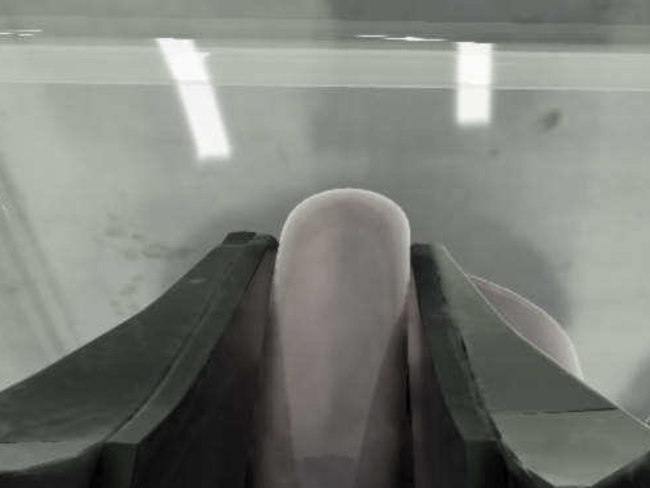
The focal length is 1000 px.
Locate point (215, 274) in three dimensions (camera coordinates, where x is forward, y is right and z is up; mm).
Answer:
(126, -13, -4)

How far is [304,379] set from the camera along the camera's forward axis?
10.9cm

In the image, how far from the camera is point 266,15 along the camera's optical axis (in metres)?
0.145

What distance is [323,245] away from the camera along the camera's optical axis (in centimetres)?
12.1

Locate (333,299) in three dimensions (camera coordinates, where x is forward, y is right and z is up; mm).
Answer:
(115, 1, -6)

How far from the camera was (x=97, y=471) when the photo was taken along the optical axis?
0.073 metres

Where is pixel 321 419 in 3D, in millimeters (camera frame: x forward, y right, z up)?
(105, 0, -18)

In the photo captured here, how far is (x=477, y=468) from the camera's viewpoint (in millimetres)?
79

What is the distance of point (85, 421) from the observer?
0.267 feet

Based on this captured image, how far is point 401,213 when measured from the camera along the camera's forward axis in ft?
0.431

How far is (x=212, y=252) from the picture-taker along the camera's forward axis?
0.136m

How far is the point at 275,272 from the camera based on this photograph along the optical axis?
4.83 inches
